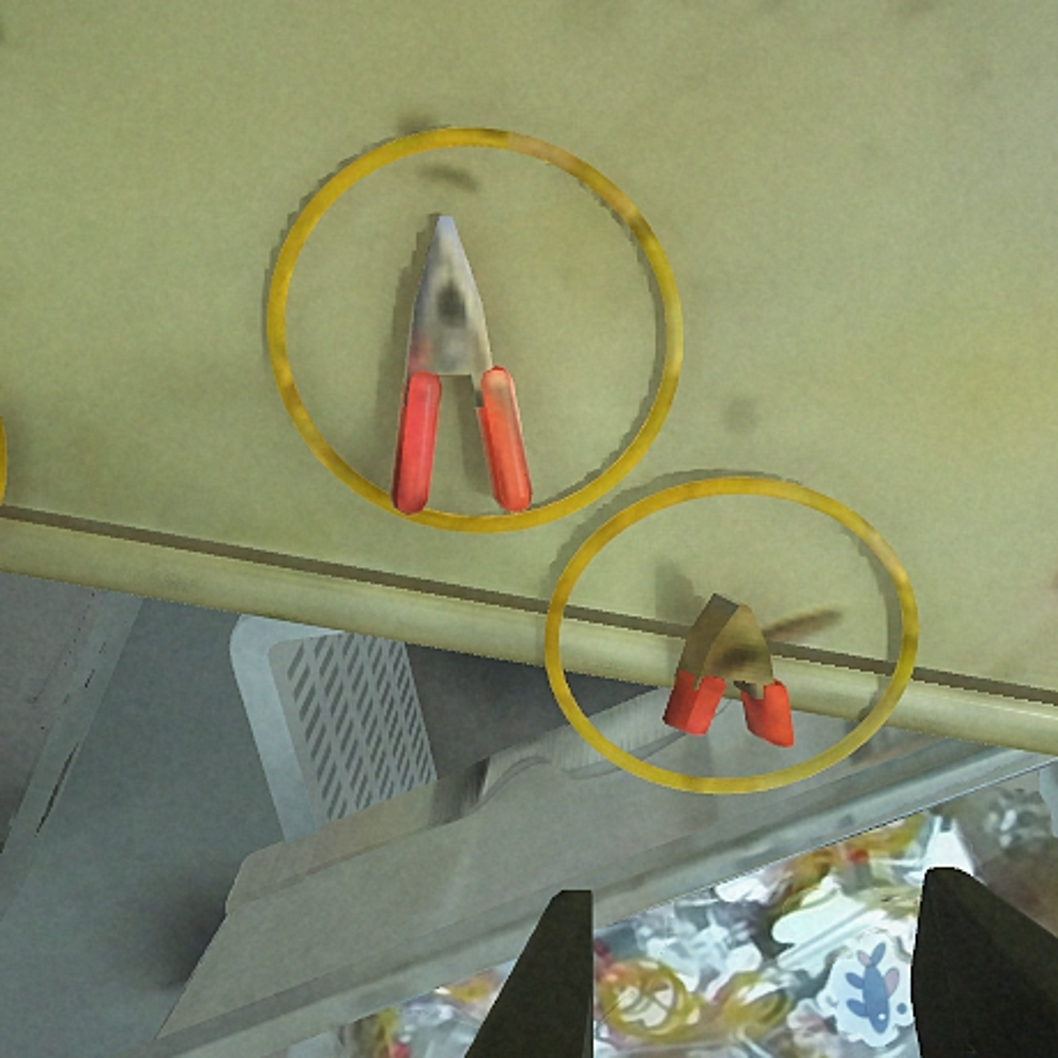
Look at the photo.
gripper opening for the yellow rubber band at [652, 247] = 1.9 in
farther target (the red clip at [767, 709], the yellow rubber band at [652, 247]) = The red clip
